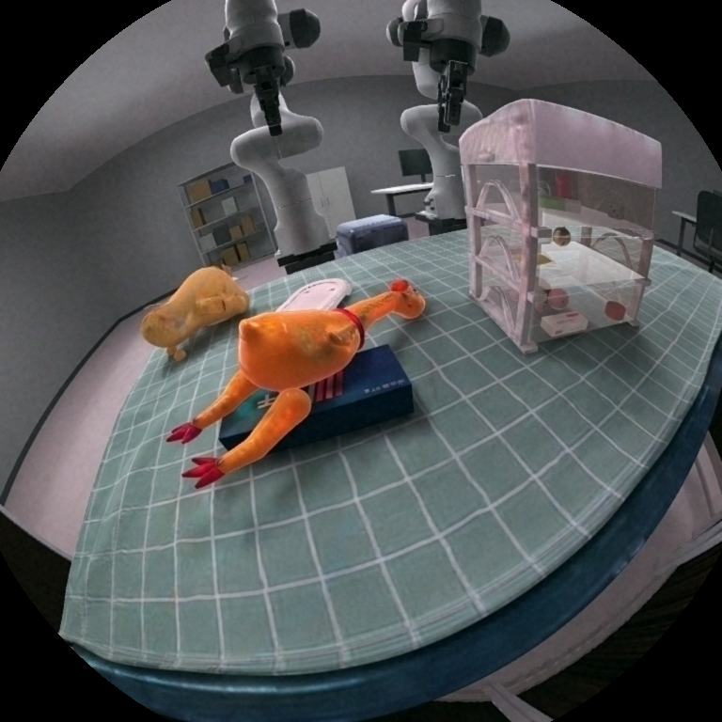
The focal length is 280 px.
### From the camera's viewpoint, is the orange rubber chicken seen at [279, 359] closer in than the yellow-orange animal toy seen at [211, 288]? Reply YES or NO.
YES

### Tell me how far into the scene the white drawers seen at [528, 211] sits, measured from the camera.
approx. 180 mm

### How far away from the viewer does the spot at pixel [329, 621] sit?
approx. 111 mm

### How far would I have to move to get from the orange rubber chicken seen at [279, 359] to the yellow-orange animal toy seen at [211, 288] in a straight line?
approx. 313 mm

### Estimate the distance between the camera and the spot at pixel [373, 494].
approx. 181 mm

### Depth reading at the spot at pixel [334, 349]?
approx. 217 mm

### what depth is the spot at pixel [626, 486] at
approx. 117 mm

